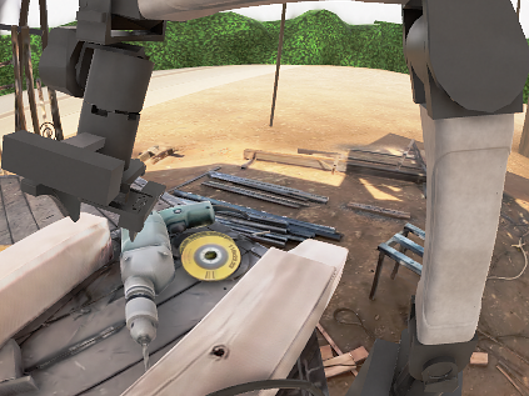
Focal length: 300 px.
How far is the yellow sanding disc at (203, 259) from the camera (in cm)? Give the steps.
Real size ≈ 10.8 cm
Opposite edges: (180, 259), (242, 259)
Size in pixels = 242 - 180 = 62 px
Depth = focal length × real size / size in pixels = 300 × 10.8 / 62 = 52.3 cm
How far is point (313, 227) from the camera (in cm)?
178.0
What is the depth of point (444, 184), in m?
0.158
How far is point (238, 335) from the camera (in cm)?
21.4
